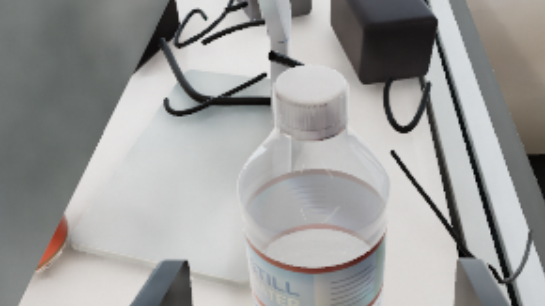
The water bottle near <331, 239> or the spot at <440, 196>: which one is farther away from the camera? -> spot at <440, 196>
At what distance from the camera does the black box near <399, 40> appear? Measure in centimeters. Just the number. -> 57.9
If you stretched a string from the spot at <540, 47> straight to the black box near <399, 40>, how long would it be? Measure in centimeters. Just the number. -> 106.3
